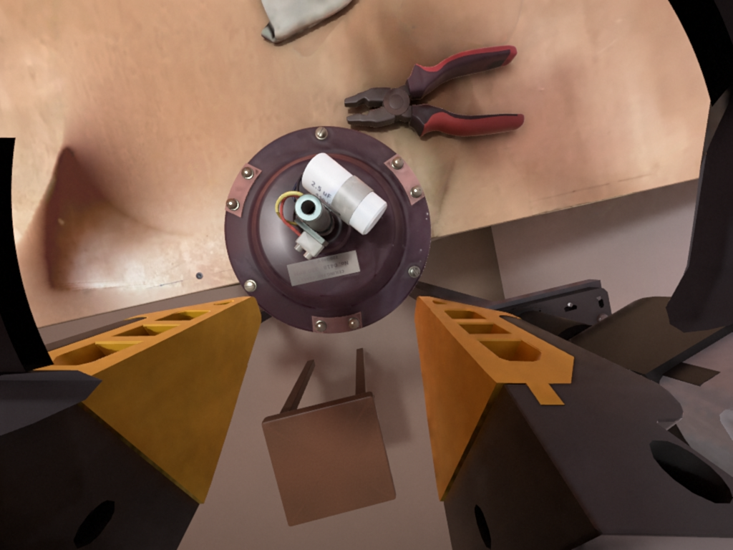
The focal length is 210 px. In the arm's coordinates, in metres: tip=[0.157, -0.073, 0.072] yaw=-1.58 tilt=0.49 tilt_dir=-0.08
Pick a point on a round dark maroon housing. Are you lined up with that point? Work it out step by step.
Round dark maroon housing: pixel (288, 213)
Where the gripper would land: (346, 287)
Error right in the image ≈ -0.046 m
Error up in the image ≈ 0.060 m
Image right, in the arm's axes = (cos(yaw), sin(yaw)) = (cos(-1.58), sin(-1.58)) = (-0.009, -1.000)
Image up, in the arm's axes = (-sin(yaw), cos(yaw)) = (1.000, -0.009)
Move = error right × image right + error up × image up = -0.046 × (-0.009, -1.000) + 0.060 × (1.000, -0.009) = (0.060, 0.045) m
Goal = tip + move = (0.157, -0.073) + (0.060, 0.045) = (0.217, -0.028) m
Distance to move = √(0.060² + 0.045²) = 0.075 m
Lined up (within 0.02 m)? 0.075 ≥ 0.02, so no
